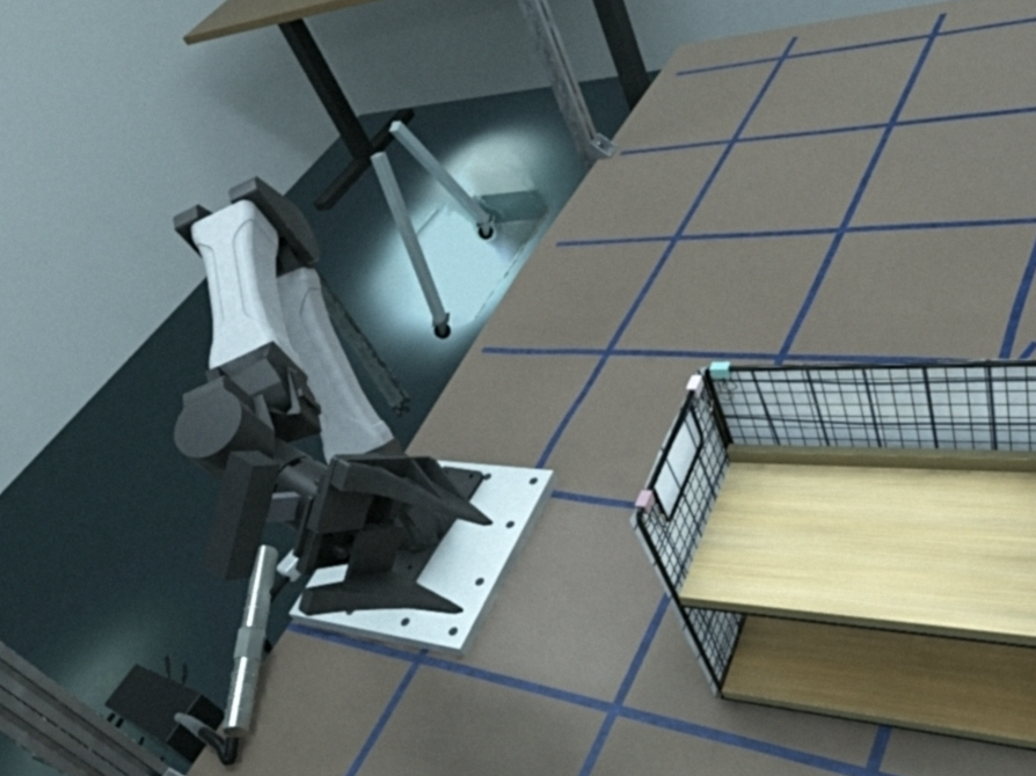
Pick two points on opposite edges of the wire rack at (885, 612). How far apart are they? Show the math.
Physical span ≈ 29.1 cm
Opposite edges: (875, 724), (884, 362)
Span in pixels = sqrt((884 - 875)^2 + (724 - 362)^2) = 362 px
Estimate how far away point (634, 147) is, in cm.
161.4
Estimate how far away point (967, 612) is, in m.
0.674
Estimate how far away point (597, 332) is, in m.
1.316
